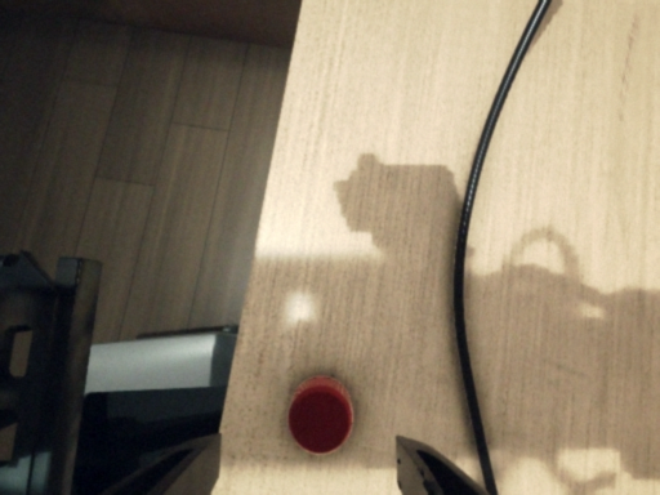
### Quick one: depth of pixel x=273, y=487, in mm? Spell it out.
One hundred fifty-one millimetres

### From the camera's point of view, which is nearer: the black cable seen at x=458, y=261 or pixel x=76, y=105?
The black cable seen at x=458, y=261

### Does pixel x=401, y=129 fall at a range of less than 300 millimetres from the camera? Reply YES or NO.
YES

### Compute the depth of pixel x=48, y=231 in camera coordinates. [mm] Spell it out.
Nine hundred thirty-five millimetres

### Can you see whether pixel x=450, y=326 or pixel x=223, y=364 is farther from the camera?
Pixel x=223, y=364

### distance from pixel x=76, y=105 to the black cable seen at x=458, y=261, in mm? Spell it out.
One thousand two hundred ninety-five millimetres

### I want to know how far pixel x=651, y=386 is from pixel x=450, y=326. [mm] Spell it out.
One hundred four millimetres

